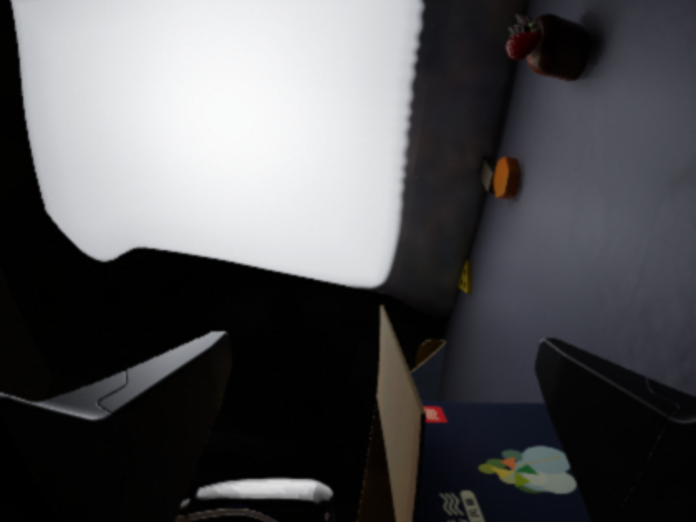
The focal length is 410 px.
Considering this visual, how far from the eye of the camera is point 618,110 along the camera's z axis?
0.790ft

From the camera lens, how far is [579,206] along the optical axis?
0.301 metres

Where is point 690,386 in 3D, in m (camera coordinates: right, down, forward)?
(0.181, 0.066, 0.156)

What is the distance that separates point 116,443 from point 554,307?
1.155 feet

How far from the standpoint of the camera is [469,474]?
6.75 inches

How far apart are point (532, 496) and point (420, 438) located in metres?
0.092

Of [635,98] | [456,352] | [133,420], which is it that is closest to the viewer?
[133,420]

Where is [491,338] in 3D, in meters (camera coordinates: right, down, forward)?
(0.176, 0.095, 0.477)

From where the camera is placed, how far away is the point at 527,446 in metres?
0.195

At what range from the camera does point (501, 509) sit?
0.146 meters

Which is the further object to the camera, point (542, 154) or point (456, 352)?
point (456, 352)

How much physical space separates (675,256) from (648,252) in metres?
0.025

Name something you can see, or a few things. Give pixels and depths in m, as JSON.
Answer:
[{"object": "brown chocolate cake", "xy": [552, 50], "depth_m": 0.277}, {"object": "orange block", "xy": [511, 181], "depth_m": 0.432}]

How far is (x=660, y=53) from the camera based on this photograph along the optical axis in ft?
0.611

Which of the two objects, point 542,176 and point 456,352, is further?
point 456,352

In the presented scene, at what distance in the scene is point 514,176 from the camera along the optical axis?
0.429m

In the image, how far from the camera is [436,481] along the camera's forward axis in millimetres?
166

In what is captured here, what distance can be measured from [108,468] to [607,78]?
1.177 ft
